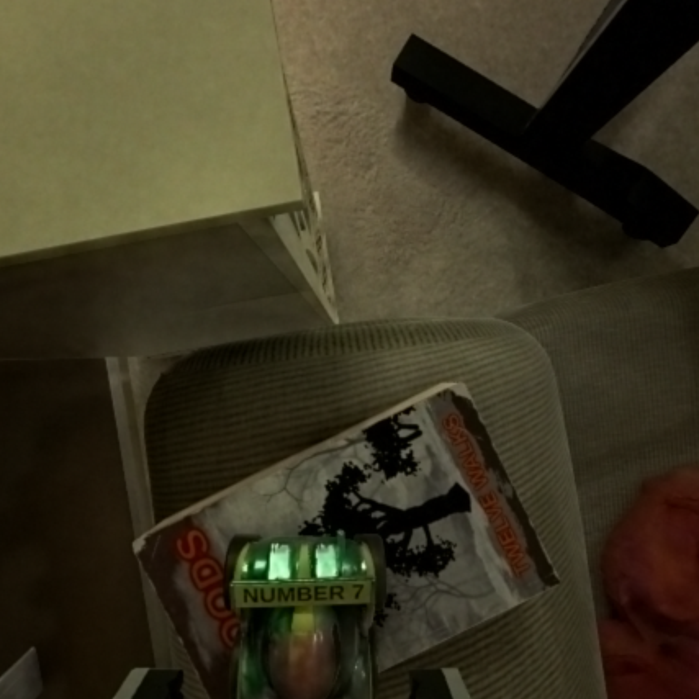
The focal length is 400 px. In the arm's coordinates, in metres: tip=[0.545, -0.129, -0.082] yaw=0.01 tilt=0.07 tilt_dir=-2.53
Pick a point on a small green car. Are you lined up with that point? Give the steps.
Small green car: pixel (329, 667)
Where the gripper would land: (299, 667)
Error right in the image ≈ 0.010 m
Error up in the image ≈ -0.004 m
Image right, in the arm's axes = (cos(yaw), sin(yaw)) = (cos(0.01), sin(0.01)) = (1.000, 0.010)
Image up, in the arm's axes = (-sin(yaw), cos(yaw)) = (-0.010, 1.000)
Move = error right × image right + error up × image up = 0.010 × (1.000, 0.010) + (-0.004) × (-0.010, 1.000) = (0.010, -0.004) m
Goal = tip + move = (0.545, -0.129) + (0.010, -0.004) = (0.555, -0.133) m
Length of the move = √(0.010² + (-0.004)²) = 0.011 m
Lined up (within 0.02 m)? 0.011 < 0.02, so yes
